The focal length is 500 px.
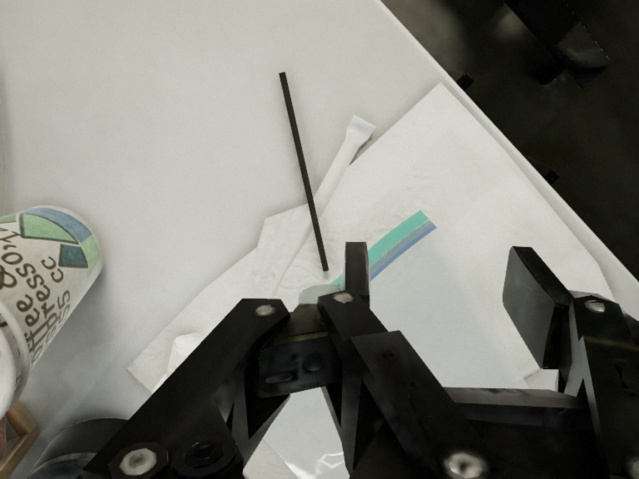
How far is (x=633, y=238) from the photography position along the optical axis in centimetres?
122.3

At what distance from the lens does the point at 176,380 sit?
0.09 metres

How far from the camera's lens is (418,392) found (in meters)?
0.09

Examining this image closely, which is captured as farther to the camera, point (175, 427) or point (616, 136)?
point (616, 136)

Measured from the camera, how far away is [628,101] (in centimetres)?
111.4

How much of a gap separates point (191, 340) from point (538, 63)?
105.2 centimetres

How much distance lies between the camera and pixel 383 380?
0.287 feet

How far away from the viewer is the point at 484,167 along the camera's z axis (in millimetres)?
292

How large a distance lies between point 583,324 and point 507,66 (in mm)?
1116

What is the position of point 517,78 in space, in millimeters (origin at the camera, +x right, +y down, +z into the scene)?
(439, -356, 1101)

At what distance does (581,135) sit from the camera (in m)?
1.14

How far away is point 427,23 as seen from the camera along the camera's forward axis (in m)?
1.07

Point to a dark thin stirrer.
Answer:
[309,191]

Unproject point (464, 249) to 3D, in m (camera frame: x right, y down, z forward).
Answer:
(0.090, 0.006, 0.308)

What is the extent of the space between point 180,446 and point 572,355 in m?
0.08

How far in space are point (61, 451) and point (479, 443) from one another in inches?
13.47

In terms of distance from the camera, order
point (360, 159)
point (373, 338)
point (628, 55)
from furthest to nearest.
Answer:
1. point (628, 55)
2. point (360, 159)
3. point (373, 338)

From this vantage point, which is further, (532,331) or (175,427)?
(532,331)
